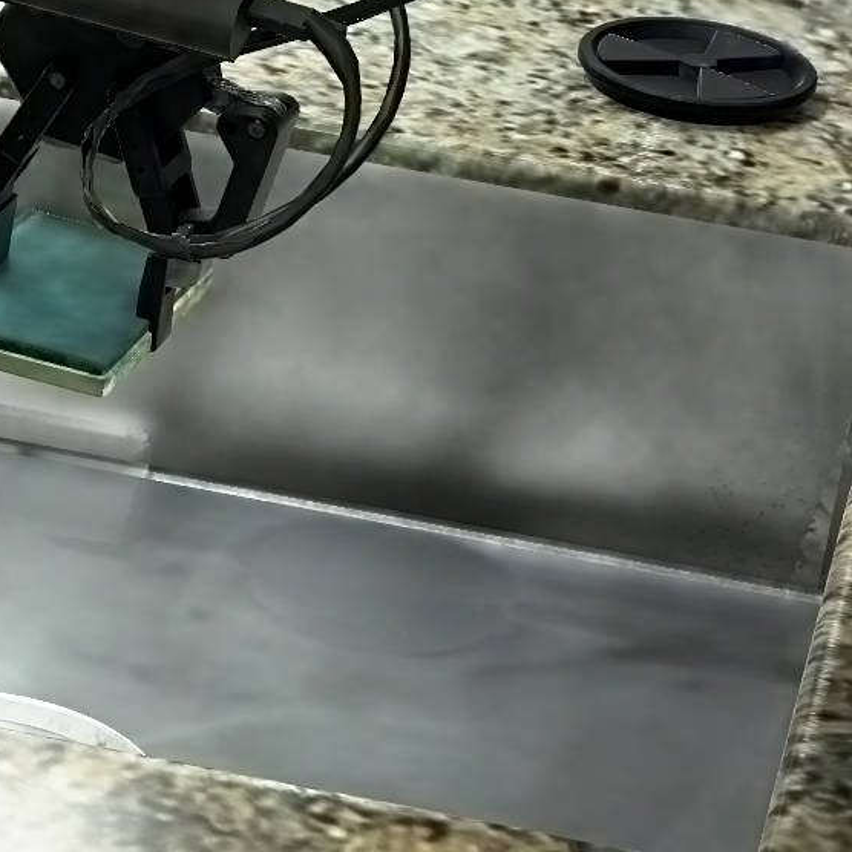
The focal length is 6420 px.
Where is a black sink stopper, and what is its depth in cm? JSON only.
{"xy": [622, 52], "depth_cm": 242.7}
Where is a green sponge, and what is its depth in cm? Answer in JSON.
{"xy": [78, 282], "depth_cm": 233.1}
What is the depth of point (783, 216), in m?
2.323
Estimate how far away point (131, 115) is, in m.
2.276
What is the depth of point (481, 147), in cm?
234.9
